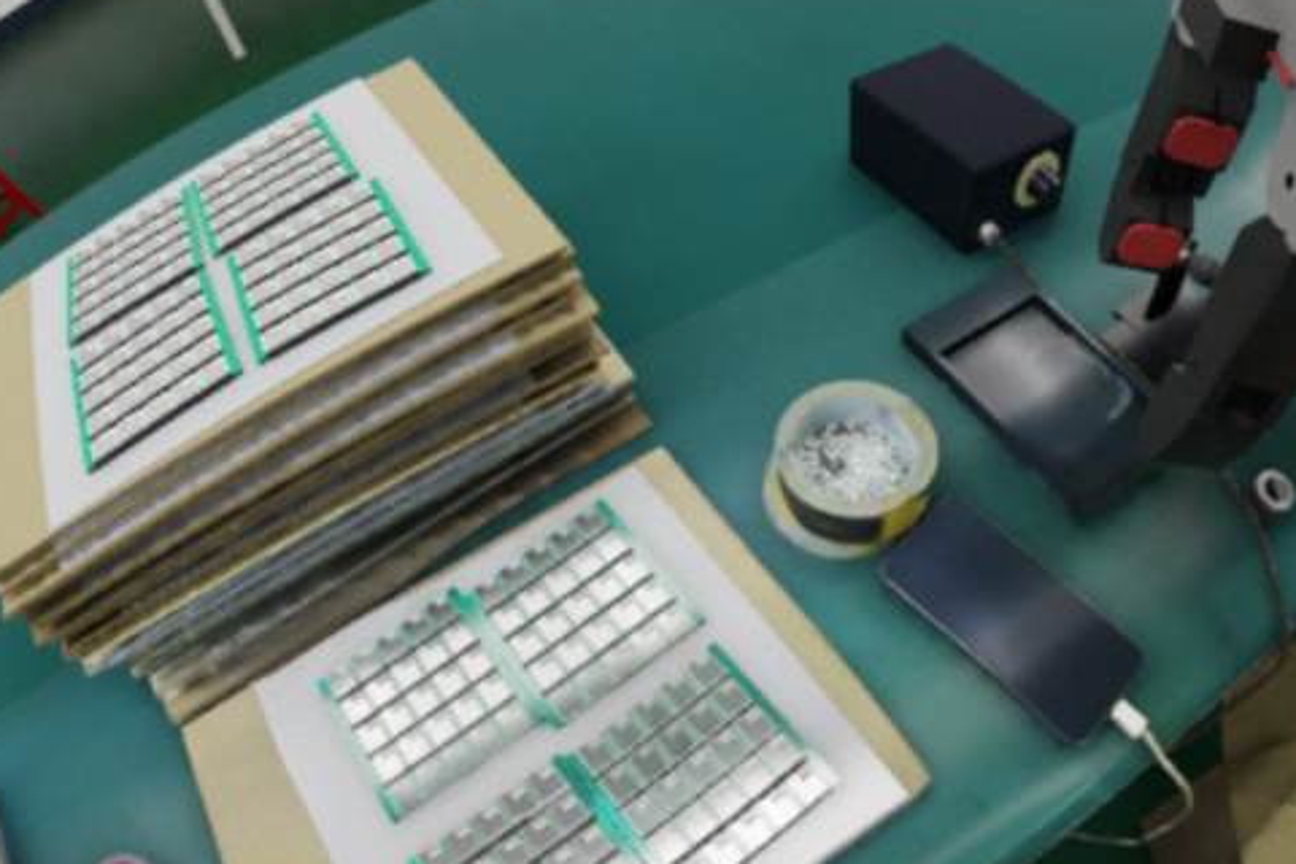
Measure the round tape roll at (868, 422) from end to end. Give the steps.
True span: about 9.3 cm
Edge pixels: (774, 446), (928, 495)
Span in pixels = sqrt((928 - 774)^2 + (495 - 446)^2) = 162 px
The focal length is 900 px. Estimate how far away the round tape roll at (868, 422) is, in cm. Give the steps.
Distance = focal length * true span / span in pixels = 900 * 9.3 / 162 = 51.7 cm
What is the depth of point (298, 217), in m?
0.495
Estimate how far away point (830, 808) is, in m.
0.431
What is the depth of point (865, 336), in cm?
58.2
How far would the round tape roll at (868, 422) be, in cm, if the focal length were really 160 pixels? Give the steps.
Distance = focal length * true span / span in pixels = 160 * 9.3 / 162 = 9.2 cm
